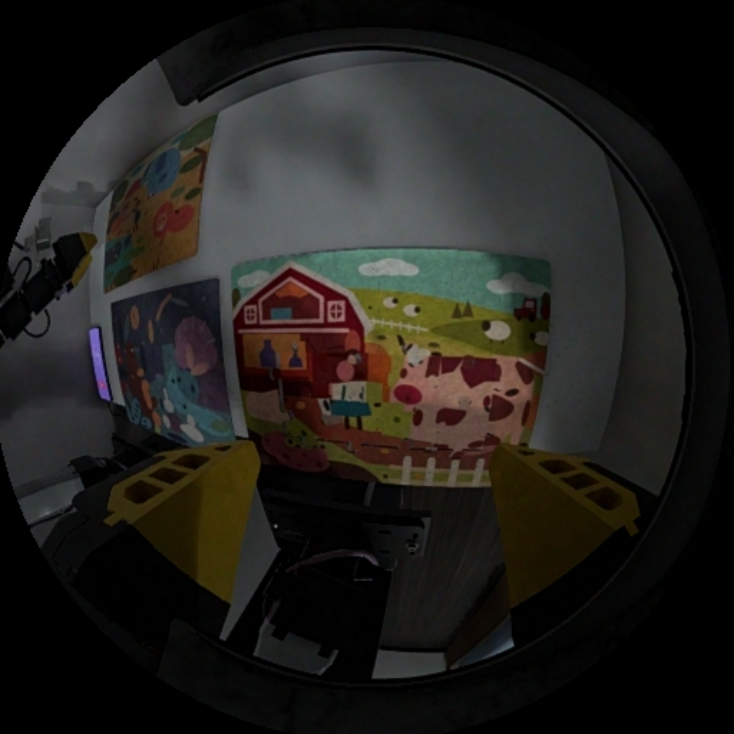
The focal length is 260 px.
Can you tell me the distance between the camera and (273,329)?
23.8 centimetres

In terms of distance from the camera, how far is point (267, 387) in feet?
0.837

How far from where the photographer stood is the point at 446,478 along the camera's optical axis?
9.51 inches

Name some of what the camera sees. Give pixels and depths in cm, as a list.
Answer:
- farm puzzle board (513,409): 21.2 cm
- phone (99,354): 32.4 cm

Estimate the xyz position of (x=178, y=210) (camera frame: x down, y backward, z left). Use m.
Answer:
(-0.203, -0.227, 0.244)

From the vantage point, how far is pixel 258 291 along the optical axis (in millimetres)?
232

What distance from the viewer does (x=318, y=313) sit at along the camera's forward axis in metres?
0.226

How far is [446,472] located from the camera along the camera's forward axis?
0.240 m

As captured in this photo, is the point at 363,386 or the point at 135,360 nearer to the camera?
the point at 363,386

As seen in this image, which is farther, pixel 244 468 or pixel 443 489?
pixel 443 489

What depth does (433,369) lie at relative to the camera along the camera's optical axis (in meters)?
0.218

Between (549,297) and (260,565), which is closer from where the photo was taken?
(549,297)

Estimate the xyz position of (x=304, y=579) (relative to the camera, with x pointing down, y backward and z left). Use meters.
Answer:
(0.173, -0.156, 0.051)

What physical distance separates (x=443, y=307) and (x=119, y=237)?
0.527 m

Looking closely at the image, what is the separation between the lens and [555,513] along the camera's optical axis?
49mm

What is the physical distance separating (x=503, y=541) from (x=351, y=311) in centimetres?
19.7

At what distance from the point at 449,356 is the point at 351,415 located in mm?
106

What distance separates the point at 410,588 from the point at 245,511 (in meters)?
1.997
